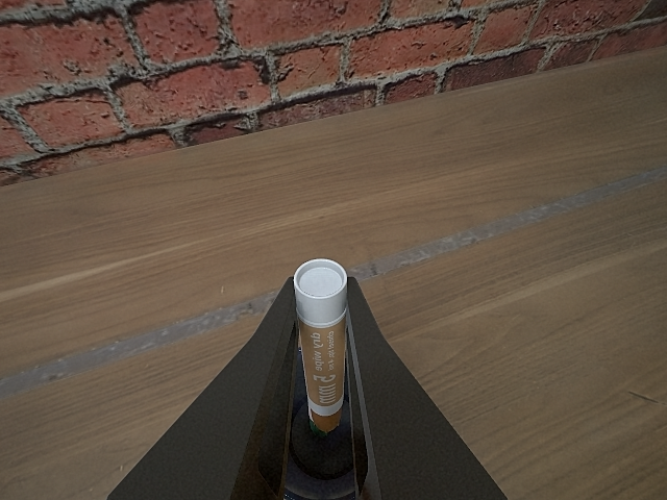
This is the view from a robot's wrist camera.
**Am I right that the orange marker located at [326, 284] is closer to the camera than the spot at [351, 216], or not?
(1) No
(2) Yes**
(2) Yes

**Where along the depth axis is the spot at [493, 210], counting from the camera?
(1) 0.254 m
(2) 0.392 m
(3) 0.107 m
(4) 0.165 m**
(2) 0.392 m

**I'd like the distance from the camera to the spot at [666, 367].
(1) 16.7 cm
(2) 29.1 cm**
(2) 29.1 cm

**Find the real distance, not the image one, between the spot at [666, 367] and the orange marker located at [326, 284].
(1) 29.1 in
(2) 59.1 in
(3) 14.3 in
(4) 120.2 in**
(3) 14.3 in

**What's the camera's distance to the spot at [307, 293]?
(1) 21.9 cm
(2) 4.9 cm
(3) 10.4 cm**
(3) 10.4 cm

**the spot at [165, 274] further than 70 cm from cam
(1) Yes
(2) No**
(2) No

